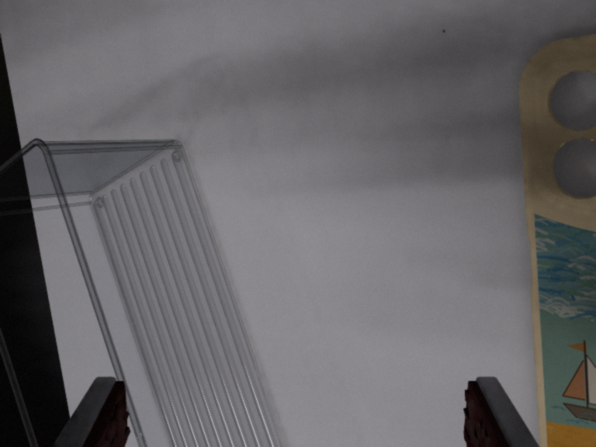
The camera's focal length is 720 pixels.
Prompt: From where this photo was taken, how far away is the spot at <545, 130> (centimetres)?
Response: 22 cm

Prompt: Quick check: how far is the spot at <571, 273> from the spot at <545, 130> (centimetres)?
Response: 4 cm

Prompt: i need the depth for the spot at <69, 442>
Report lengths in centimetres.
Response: 15 cm

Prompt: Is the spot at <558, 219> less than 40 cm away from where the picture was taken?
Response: yes

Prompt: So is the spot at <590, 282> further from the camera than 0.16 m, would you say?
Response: yes

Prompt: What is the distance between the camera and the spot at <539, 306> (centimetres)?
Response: 23 cm

